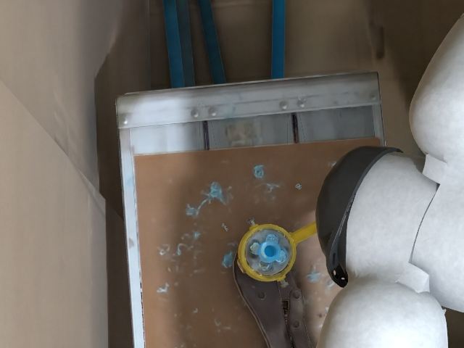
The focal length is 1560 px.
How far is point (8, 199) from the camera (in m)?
1.186
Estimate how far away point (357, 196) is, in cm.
124.3
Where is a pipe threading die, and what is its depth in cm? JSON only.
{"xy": [248, 252], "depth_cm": 157.0}
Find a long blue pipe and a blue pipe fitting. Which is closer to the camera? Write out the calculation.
Long blue pipe: pixel (174, 73), depth ≈ 238.2 cm
Blue pipe fitting: pixel (268, 252), depth ≈ 161.3 cm
Compare the depths: 161.3 < 238.2
Closer: blue pipe fitting
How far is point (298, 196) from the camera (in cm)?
166.9
